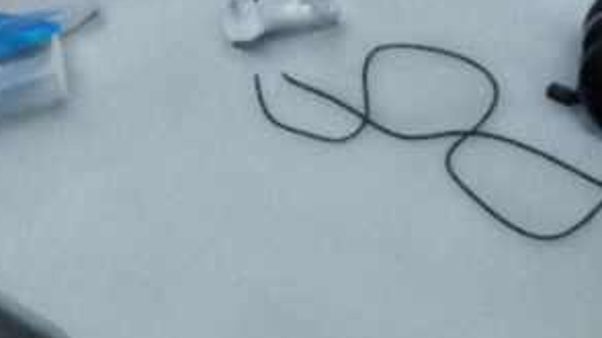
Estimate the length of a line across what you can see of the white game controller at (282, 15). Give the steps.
Physical size ≈ 12.7 cm
Edges: (223, 15), (339, 15)
Apparent size = 339 - 223 = 116 px
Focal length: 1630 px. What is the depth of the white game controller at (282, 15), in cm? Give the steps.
Distance = focal length × physical size / apparent size = 1630 × 12.7 / 116 = 178.5 cm
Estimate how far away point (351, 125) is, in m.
1.671
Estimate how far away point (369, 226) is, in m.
1.569
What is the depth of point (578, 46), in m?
1.738
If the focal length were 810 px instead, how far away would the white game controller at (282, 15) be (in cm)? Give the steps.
Distance = focal length × physical size / apparent size = 810 × 12.7 / 116 = 88.7 cm
